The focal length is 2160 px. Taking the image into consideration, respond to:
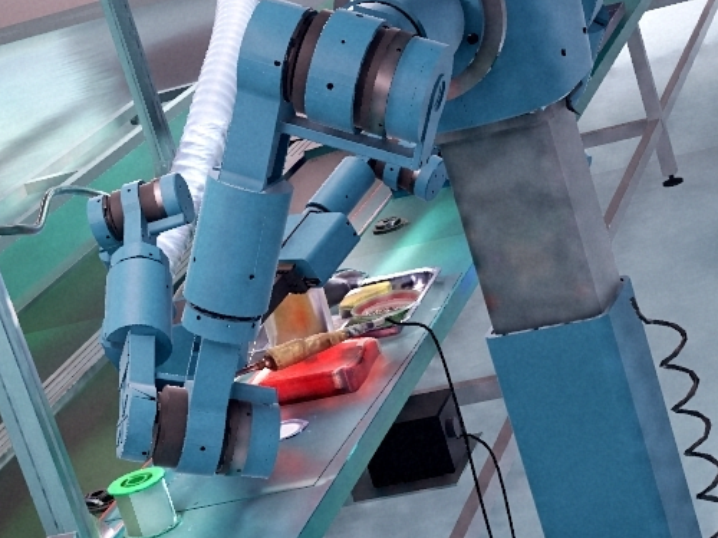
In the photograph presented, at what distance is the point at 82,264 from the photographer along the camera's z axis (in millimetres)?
3788

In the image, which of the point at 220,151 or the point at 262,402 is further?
the point at 220,151

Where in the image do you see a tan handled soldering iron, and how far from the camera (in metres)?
(292,356), 2.635 metres

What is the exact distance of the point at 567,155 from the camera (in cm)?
231.4

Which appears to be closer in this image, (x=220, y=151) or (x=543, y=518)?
(x=543, y=518)

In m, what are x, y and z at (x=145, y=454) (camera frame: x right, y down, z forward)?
(-0.201, 0.175, 2.041)

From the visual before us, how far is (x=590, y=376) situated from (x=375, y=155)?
1.641 ft

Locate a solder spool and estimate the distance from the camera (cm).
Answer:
(158, 515), 231.3 cm

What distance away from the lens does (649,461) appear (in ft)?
7.724

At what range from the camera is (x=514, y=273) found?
232.7cm

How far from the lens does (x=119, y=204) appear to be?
88.56 inches

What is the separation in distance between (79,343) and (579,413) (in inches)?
43.94

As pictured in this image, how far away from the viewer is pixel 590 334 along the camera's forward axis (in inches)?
91.06

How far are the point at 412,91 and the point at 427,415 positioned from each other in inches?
43.03

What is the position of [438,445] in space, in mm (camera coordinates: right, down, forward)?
(108, 238, 2925)

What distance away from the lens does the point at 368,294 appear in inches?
114.86

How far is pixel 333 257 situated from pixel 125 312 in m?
0.471

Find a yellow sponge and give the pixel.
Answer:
(358, 293)

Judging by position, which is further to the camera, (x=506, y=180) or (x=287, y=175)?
(x=287, y=175)

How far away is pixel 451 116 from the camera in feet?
7.347
